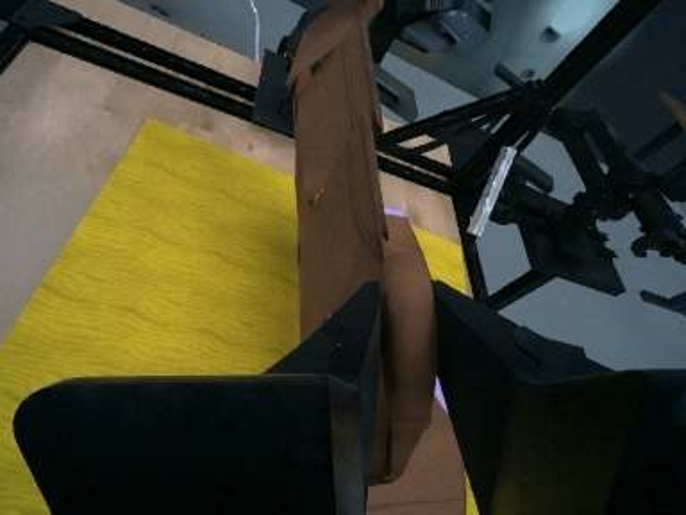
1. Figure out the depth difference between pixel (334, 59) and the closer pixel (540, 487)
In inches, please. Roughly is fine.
7
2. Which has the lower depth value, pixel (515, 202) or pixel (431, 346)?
pixel (431, 346)
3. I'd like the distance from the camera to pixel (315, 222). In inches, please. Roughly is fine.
9
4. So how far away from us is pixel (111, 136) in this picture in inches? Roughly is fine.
21
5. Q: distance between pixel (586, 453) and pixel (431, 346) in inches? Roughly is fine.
2
